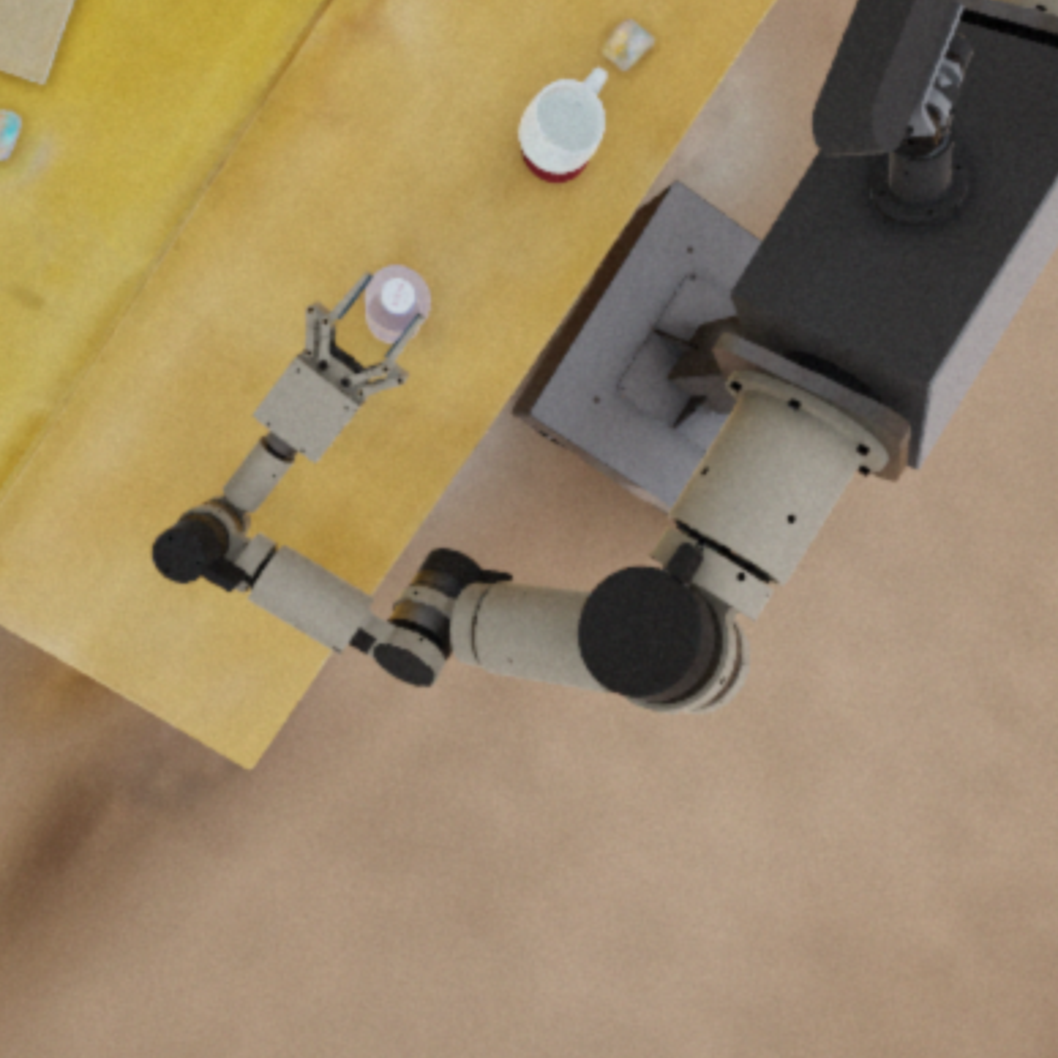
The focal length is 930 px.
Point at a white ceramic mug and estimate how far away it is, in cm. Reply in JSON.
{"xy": [568, 140], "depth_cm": 116.6}
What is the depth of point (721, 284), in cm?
168.2
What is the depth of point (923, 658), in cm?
213.2
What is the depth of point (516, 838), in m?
2.015
